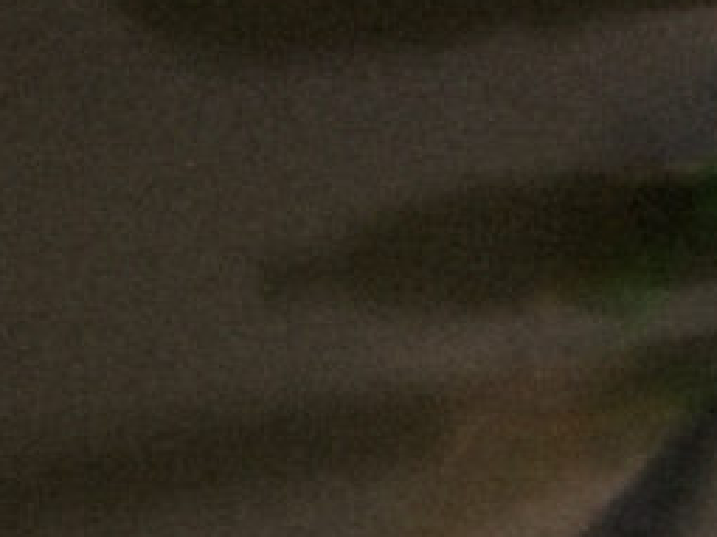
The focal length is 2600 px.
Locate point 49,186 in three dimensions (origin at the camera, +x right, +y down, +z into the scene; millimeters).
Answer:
(-237, -63, 2014)

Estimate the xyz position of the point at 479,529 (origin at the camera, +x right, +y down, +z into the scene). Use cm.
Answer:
(8.6, 18.7, 185.7)

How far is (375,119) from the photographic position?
2.01m

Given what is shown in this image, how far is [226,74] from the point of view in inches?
80.25

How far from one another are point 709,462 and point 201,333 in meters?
0.39

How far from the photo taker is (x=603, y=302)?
192.0 cm

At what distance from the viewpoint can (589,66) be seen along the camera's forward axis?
200.4cm

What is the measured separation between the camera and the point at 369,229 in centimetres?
196.7

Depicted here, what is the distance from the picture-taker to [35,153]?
2.03 metres

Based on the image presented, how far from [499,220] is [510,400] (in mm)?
146

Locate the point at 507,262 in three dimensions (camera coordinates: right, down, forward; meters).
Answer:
(0.111, -0.004, 1.942)

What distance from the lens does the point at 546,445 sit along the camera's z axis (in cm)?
187.7

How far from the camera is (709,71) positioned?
1990 mm

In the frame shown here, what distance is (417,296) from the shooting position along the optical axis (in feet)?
6.36
